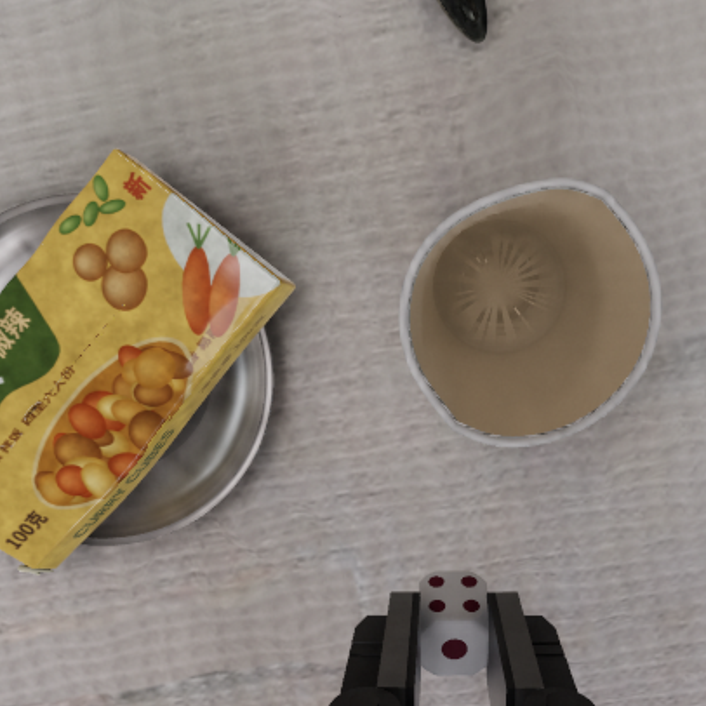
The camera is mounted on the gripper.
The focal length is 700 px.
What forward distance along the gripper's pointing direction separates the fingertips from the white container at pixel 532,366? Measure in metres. 0.106m forward.
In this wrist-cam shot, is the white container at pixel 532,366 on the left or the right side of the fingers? Confirmed: right.
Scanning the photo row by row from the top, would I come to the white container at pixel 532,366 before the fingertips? Yes.
